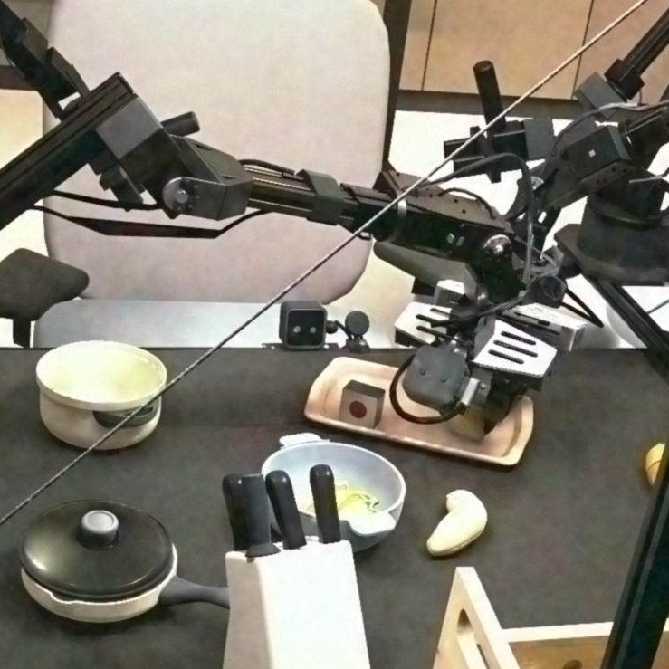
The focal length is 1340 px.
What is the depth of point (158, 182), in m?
0.960
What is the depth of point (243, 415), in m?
1.301
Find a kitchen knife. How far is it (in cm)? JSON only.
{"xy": [290, 531], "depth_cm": 89.9}
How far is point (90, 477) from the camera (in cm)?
117.2
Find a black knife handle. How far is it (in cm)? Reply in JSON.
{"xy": [323, 487], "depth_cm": 91.0}
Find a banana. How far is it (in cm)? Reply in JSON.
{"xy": [455, 530], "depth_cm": 113.9}
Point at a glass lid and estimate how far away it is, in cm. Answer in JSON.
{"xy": [53, 543], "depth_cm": 100.8}
